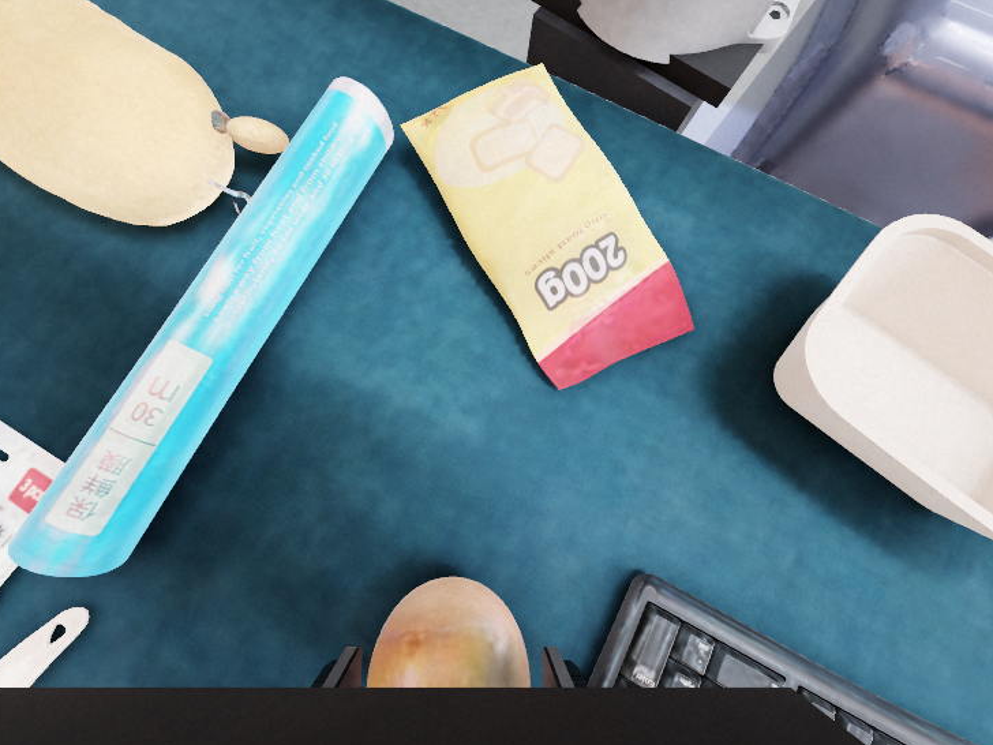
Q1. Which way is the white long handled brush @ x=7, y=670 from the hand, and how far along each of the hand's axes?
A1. left: 23.2 cm; down: 1.2 cm; forward: 1.3 cm

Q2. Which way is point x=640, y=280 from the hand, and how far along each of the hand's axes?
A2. right: 11.2 cm; up: 20.3 cm; forward: 1.1 cm

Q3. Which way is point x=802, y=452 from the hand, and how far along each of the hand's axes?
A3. right: 21.1 cm; up: 10.0 cm; forward: 2.7 cm

